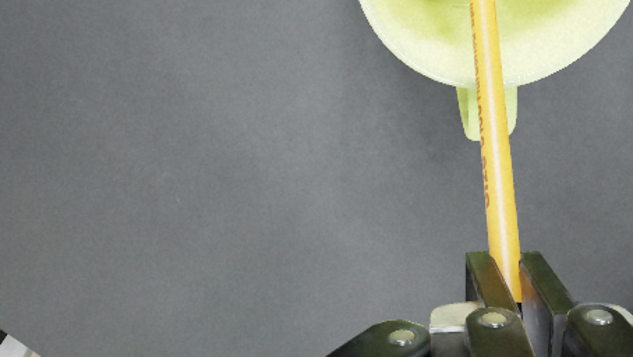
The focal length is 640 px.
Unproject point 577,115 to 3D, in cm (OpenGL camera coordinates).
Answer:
(12.8, 3.1, -30.6)

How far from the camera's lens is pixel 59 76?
31.8cm

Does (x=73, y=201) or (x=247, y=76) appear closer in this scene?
(x=247, y=76)

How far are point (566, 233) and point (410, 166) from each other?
97 millimetres

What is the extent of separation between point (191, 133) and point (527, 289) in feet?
0.718

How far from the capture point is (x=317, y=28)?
29.5 centimetres

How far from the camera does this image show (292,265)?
36.9 centimetres

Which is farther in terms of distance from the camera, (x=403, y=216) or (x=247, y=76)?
(x=403, y=216)

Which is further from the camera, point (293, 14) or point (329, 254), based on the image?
point (329, 254)

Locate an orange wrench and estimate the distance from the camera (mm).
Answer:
(499,232), 160 mm

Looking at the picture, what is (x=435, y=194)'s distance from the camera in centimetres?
33.7

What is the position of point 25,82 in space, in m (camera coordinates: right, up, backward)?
(-0.141, 0.046, -0.322)

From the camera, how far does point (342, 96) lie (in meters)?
0.312

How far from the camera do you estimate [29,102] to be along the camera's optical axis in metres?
0.327

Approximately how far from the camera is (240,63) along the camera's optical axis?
307 mm

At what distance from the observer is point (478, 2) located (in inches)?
7.25

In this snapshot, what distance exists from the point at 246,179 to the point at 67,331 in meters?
0.167

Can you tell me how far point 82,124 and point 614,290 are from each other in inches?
12.09
